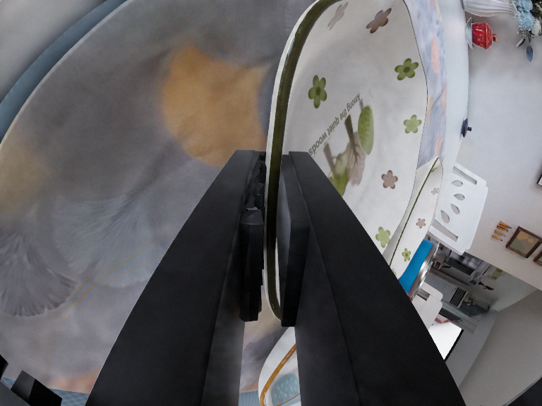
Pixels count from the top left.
The distance from the surface at (51, 356) to the surface at (113, 318) is 4.5cm.
The distance from the red tea cup seen at (476, 30) to the surface at (488, 60) is 17.9cm.
The distance from the white chair seen at (473, 204) to the surface at (459, 154) is 35.0cm.
